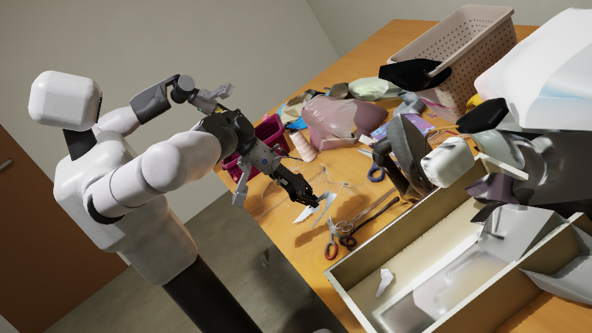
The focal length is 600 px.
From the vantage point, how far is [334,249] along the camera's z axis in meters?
1.453

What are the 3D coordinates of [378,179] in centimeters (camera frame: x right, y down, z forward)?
(22.1, 3.6, 160.5)

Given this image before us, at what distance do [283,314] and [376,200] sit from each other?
1350mm

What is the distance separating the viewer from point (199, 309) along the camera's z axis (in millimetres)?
1610

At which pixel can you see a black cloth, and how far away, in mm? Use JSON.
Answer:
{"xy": [408, 79], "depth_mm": 1510}

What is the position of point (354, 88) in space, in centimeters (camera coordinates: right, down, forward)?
(18.4, -24.8, 190.3)

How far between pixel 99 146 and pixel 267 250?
1.945 metres

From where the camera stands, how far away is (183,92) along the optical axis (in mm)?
1979

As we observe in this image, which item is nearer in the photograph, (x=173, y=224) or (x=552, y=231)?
(x=552, y=231)

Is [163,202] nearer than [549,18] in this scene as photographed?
Yes

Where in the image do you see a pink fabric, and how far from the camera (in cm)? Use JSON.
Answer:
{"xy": [331, 115], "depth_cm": 184.7}

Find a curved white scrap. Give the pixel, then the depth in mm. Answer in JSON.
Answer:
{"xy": [327, 196], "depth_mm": 1438}

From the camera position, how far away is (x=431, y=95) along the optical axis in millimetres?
1559

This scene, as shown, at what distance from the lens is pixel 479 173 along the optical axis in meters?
1.311

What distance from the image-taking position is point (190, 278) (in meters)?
1.578

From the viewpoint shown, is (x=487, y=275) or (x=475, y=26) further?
(x=475, y=26)

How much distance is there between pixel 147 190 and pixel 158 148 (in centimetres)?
8.8

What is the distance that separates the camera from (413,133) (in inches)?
52.77

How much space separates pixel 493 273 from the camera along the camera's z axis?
110.3 cm

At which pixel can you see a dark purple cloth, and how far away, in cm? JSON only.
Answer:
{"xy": [489, 190], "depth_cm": 110.4}

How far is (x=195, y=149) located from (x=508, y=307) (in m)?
0.607
